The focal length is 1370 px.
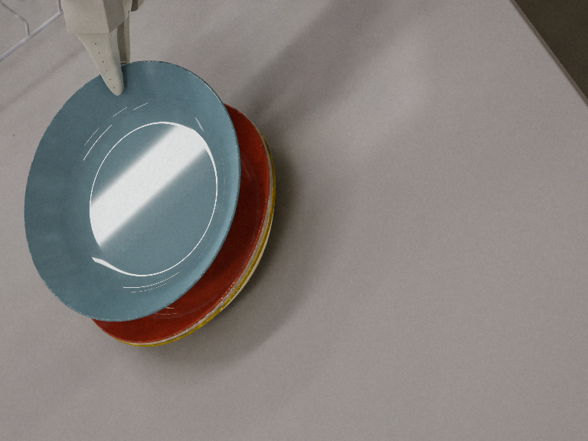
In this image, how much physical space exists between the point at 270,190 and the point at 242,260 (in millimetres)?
65

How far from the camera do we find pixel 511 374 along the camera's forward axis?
0.865 m

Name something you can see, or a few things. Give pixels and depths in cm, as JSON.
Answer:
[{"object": "cream plate", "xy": [262, 234], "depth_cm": 98.8}, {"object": "blue plate", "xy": [162, 174], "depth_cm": 104.5}]

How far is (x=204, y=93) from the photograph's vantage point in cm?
101.2

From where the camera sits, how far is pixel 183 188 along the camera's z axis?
3.389 ft

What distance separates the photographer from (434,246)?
0.939 metres

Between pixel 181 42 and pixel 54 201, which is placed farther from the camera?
pixel 181 42

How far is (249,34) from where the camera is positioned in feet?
3.735

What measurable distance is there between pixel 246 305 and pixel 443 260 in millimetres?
172

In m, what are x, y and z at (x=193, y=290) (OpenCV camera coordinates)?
(-0.077, 0.054, 1.052)

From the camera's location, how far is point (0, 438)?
44.92 inches

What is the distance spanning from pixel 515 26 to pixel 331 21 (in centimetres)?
17.3

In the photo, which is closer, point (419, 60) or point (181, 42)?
point (419, 60)

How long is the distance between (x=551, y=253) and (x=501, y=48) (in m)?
0.168

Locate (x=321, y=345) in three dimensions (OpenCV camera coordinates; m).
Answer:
(0.020, 0.088, 0.967)

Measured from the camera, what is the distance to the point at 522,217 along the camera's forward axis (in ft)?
2.965

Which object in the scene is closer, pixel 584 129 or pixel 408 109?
pixel 584 129

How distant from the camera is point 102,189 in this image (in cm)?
107.2
